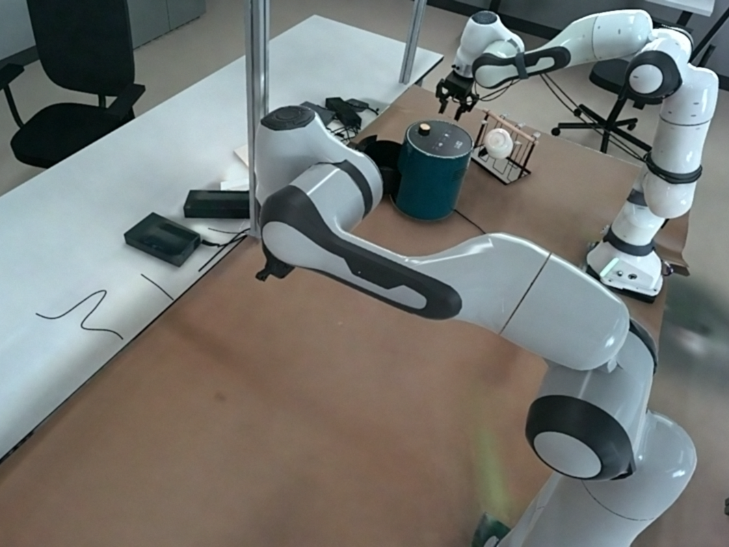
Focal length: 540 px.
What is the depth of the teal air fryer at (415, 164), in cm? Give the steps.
Real size: about 29.9 cm
Opposite edges: (406, 131), (430, 220)
Apparent size = sqrt((430 - 406)^2 + (220 - 131)^2) = 92 px
Depth = focal length * real size / apparent size = 540 * 29.9 / 92 = 175.5 cm
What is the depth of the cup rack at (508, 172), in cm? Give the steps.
Real size: about 21.9 cm
Opposite edges: (475, 141), (530, 154)
Apparent size = sqrt((530 - 475)^2 + (154 - 141)^2) = 57 px
Depth = focal length * real size / apparent size = 540 * 21.9 / 57 = 207.5 cm
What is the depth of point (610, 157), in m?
2.141
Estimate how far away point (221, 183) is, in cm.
188.5
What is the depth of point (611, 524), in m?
0.671
